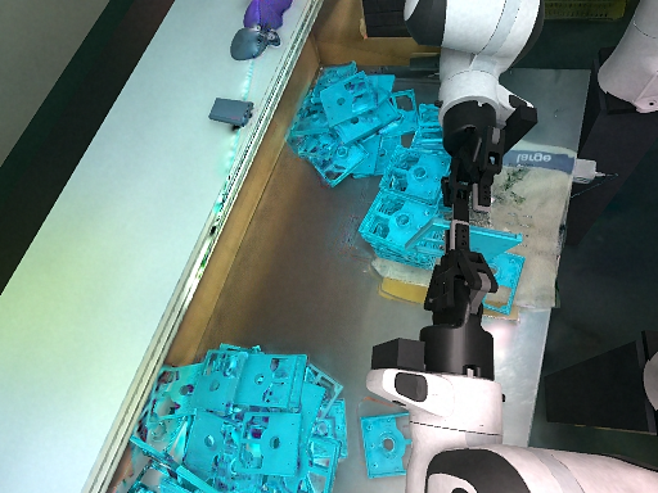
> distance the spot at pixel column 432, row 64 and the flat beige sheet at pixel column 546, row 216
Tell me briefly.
~47.3cm
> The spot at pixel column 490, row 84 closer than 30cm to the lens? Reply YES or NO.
NO
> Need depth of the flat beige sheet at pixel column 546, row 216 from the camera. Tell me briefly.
Close to 75.4cm.
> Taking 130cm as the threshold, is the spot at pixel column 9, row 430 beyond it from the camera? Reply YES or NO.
NO
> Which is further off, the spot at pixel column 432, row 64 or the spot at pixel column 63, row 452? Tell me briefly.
That's the spot at pixel column 432, row 64.
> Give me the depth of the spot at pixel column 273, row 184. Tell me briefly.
It's roughly 99.3cm from the lens.
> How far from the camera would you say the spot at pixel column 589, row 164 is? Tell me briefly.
Roughly 85.0cm.
